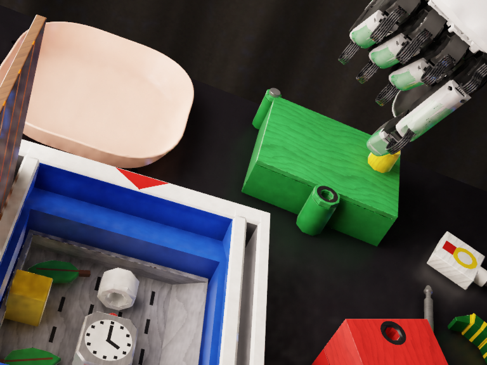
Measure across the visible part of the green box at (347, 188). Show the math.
Real span ~ 11.4 cm
Opposite edges: (255, 143), (398, 213)
Apparent span = sqrt((398 - 255)**2 + (213 - 143)**2) = 159 px
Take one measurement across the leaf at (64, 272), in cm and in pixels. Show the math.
Real span ~ 3.4 cm
Opposite edges: (28, 268), (89, 276)
Apparent span = sqrt((89 - 28)**2 + (276 - 268)**2) = 62 px
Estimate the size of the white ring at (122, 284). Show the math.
Real span ~ 2.3 cm
Opposite edges: (113, 309), (123, 269)
Apparent span = sqrt((123 - 113)**2 + (309 - 269)**2) = 41 px
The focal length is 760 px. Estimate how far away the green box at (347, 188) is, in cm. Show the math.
Distance from the camera = focal length * real span / apparent span = 760 * 11.4 / 159 = 54.5 cm
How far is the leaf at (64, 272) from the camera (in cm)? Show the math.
Distance from the camera = focal length * real span / apparent span = 760 * 3.4 / 62 = 41.7 cm
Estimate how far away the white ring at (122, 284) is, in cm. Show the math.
Distance from the camera = focal length * real span / apparent span = 760 * 2.3 / 41 = 42.6 cm
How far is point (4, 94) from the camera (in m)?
0.316
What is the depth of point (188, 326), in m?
0.422
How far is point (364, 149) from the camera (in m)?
0.582
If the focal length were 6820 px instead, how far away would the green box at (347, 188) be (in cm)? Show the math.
Distance from the camera = focal length * real span / apparent span = 6820 * 11.4 / 159 = 489.0 cm
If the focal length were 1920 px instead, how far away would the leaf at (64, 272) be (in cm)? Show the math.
Distance from the camera = focal length * real span / apparent span = 1920 * 3.4 / 62 = 105.3 cm
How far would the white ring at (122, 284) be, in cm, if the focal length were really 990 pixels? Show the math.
Distance from the camera = focal length * real span / apparent span = 990 * 2.3 / 41 = 55.5 cm
